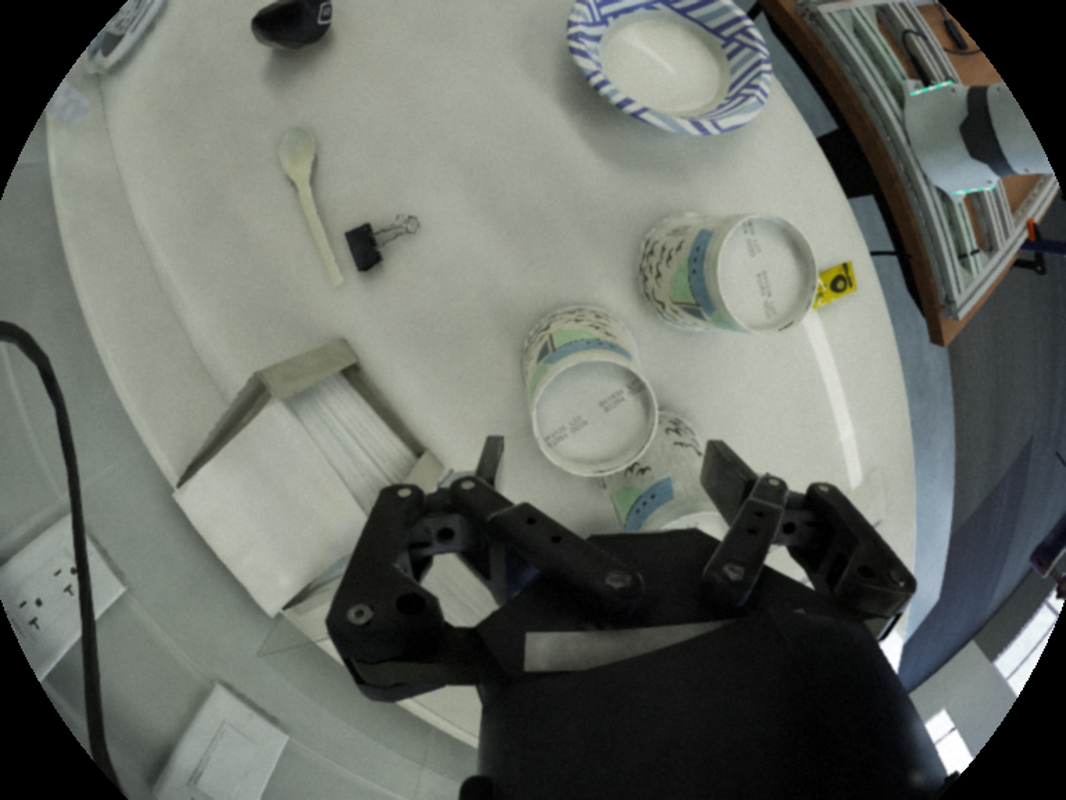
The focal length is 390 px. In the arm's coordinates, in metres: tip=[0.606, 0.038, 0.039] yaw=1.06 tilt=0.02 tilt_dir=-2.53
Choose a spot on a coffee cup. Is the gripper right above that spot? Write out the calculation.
Coffee cup: pixel (729, 259)
Spot straight below the gripper: (599, 426)
Error right in the image ≈ 0.060 m
Error up in the image ≈ 0.086 m
Image right, in the arm's axes = (cos(yaw), sin(yaw)) = (cos(1.06), sin(1.06)) = (0.489, 0.872)
Image up, in the arm's axes = (-sin(yaw), cos(yaw)) = (-0.872, 0.489)
Move = error right × image right + error up × image up = 0.060 × (0.489, 0.872) + 0.086 × (-0.872, 0.489) = (-0.046, 0.094) m
New position = tip + move = (0.606, 0.038) + (-0.046, 0.094) = (0.560, 0.132) m
Distance to move = √((-0.046)² + 0.094²) = 0.105 m
Lined up (within 0.02 m)? 0.105 ≥ 0.02, so no
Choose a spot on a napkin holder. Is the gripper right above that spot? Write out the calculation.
Napkin holder: pixel (311, 371)
Spot straight below the gripper: (599, 426)
Error right in the image ≈ -0.182 m
Error up in the image ≈ 0.015 m
Image right, in the arm's axes = (cos(yaw), sin(yaw)) = (cos(1.06), sin(1.06)) = (0.489, 0.872)
Image up, in the arm's axes = (-sin(yaw), cos(yaw)) = (-0.872, 0.489)
Move = error right × image right + error up × image up = -0.182 × (0.489, 0.872) + 0.015 × (-0.872, 0.489) = (-0.102, -0.151) m
New position = tip + move = (0.606, 0.038) + (-0.102, -0.151) = (0.504, -0.113) m
Distance to move = √((-0.102)² + (-0.151)²) = 0.182 m
Lined up (within 0.02 m)? 0.182 ≥ 0.02, so no
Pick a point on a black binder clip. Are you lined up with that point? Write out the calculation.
Black binder clip: pixel (362, 260)
Spot straight below the gripper: (599, 426)
Error right in the image ≈ -0.164 m
Error up in the image ≈ 0.087 m
Image right, in the arm's axes = (cos(yaw), sin(yaw)) = (cos(1.06), sin(1.06)) = (0.489, 0.872)
Image up, in the arm's axes = (-sin(yaw), cos(yaw)) = (-0.872, 0.489)
Move = error right × image right + error up × image up = -0.164 × (0.489, 0.872) + 0.087 × (-0.872, 0.489) = (-0.156, -0.100) m
New position = tip + move = (0.606, 0.038) + (-0.156, -0.100) = (0.450, -0.062) m
Distance to move = √((-0.156)² + (-0.100)²) = 0.185 m
Lined up (within 0.02 m)? 0.185 ≥ 0.02, so no
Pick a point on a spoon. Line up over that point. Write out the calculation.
Spoon: pixel (294, 152)
Spot straight below the gripper: (599, 426)
Error right in the image ≈ -0.240 m
Error up in the image ≈ 0.190 m
Image right, in the arm's axes = (cos(yaw), sin(yaw)) = (cos(1.06), sin(1.06)) = (0.489, 0.872)
Image up, in the arm's axes = (-sin(yaw), cos(yaw)) = (-0.872, 0.489)
Move = error right × image right + error up × image up = -0.240 × (0.489, 0.872) + 0.190 × (-0.872, 0.489) = (-0.283, -0.116) m
New position = tip + move = (0.606, 0.038) + (-0.283, -0.116) = (0.323, -0.078) m
Distance to move = √((-0.283)² + (-0.116)²) = 0.306 m
Already lined up (within 0.02 m)? 0.306 ≥ 0.02, so no
